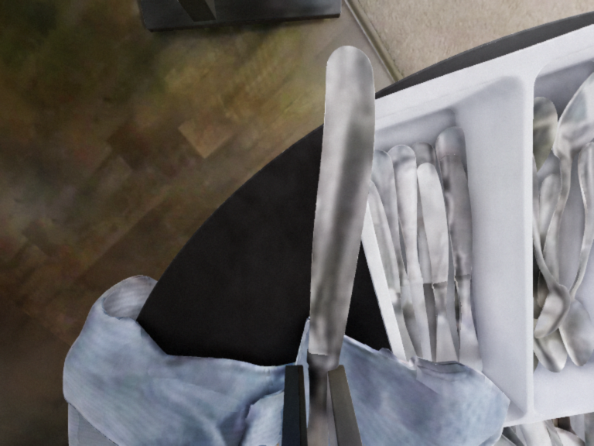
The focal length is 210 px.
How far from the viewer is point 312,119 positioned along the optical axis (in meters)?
0.82

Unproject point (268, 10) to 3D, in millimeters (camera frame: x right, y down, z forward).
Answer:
(-95, -713, 713)

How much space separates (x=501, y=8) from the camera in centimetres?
71.5

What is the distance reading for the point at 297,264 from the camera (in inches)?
7.49

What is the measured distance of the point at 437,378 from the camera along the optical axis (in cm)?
15.6

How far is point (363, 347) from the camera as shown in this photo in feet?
0.54

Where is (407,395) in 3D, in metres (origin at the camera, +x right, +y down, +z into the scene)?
(0.083, 0.129, 0.159)

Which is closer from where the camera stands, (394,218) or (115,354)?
(394,218)

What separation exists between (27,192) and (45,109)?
1.219ft

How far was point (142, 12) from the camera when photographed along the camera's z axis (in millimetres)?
719

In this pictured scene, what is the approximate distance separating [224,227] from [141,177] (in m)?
0.95

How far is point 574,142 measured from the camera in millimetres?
155

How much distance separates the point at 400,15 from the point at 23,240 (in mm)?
1813

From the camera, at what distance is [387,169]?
0.507 ft

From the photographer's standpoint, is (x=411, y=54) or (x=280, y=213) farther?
(x=411, y=54)

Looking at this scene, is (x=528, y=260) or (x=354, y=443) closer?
(x=354, y=443)

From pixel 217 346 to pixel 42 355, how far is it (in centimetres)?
174.0
